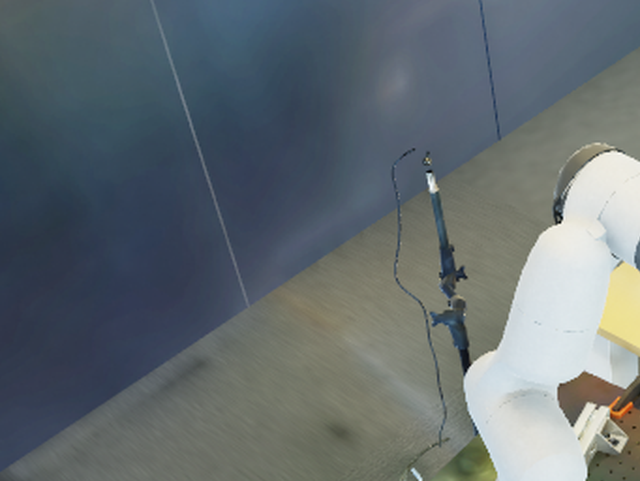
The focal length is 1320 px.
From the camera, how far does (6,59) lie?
316.3 cm

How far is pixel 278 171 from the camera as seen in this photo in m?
3.81

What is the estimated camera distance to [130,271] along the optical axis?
3607 millimetres

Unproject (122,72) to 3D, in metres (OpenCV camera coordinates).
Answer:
(-0.490, -0.418, 3.372)

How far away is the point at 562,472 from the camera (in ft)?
5.29

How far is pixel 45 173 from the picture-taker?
3337 mm

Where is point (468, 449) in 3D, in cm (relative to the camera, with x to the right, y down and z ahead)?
(24.8, 35.1, 219.7)

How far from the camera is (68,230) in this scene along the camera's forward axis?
3.44 m

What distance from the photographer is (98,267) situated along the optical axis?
11.605 feet

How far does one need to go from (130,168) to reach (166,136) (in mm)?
128

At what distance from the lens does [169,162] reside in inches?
140.18

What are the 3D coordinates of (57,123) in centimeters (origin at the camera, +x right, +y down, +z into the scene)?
(-64.1, -28.6, 330.7)

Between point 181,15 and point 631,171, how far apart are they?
6.688ft

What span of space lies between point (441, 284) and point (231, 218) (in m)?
1.55

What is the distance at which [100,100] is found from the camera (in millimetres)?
3360
